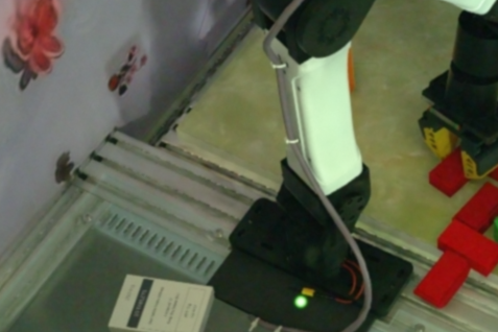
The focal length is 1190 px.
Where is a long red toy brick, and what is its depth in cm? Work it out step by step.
Location: (447, 168)
Opposite edges: (441, 161), (464, 185)
Size in pixels = √((464 − 441)² + (185 − 161)²) = 33 px
Real size ≈ 3.8 cm
Distance from the camera = focal length × real size / size in pixels = 1190 × 3.8 / 33 = 137.0 cm
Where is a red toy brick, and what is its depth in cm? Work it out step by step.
Location: (471, 246)
Opposite edges: (442, 231), (497, 263)
Size in pixels = √((497 − 442)² + (263 − 231)²) = 64 px
Real size ≈ 6.8 cm
Distance from the camera = focal length × real size / size in pixels = 1190 × 6.8 / 64 = 126.4 cm
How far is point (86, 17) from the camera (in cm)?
129.8
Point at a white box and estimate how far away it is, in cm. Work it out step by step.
Location: (143, 298)
Opposite edges: (115, 302), (207, 317)
Size in pixels = √((207 − 115)² + (317 − 302)²) = 93 px
Real size ≈ 10.0 cm
Distance from the camera = focal length × real size / size in pixels = 1190 × 10.0 / 93 = 128.0 cm
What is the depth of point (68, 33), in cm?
128.2
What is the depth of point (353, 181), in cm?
116.9
